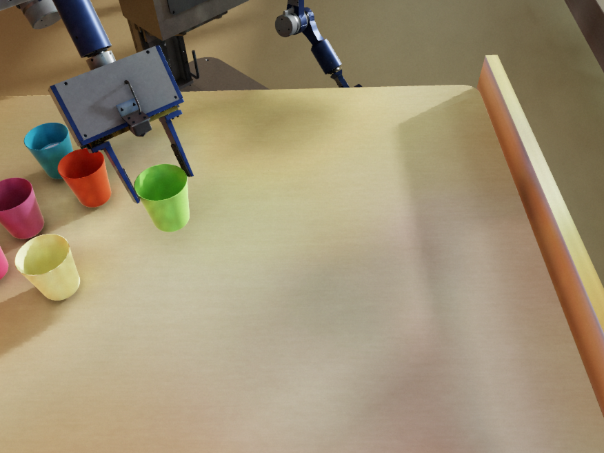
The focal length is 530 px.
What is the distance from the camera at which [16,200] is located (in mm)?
899

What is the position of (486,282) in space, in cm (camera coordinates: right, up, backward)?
(28.4, -8.6, -82.4)

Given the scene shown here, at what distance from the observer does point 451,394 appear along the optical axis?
0.709 metres

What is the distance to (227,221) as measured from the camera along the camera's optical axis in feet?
3.004

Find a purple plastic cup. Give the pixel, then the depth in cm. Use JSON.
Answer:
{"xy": [16, 200], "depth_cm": 89.9}

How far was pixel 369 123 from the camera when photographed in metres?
1.082

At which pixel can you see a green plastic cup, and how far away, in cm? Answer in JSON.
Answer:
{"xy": [154, 185], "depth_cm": 80.7}

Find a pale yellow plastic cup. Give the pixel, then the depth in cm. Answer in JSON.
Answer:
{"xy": [61, 273], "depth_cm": 76.4}

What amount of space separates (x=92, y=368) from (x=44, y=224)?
311 mm

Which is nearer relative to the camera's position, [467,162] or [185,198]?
[185,198]

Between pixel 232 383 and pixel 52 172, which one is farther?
pixel 52 172

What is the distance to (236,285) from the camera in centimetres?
82.9

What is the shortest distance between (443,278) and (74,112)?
0.582m

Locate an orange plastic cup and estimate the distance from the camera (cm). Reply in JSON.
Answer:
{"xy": [92, 190], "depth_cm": 90.1}

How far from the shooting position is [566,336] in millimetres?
762

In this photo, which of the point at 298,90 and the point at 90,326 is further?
the point at 298,90

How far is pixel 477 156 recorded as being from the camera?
1010 millimetres

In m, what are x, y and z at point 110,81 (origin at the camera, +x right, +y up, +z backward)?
(-0.253, 0.192, -0.698)

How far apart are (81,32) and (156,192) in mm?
248

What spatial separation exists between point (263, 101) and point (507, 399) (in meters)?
0.746

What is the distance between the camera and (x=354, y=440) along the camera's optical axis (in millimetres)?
673
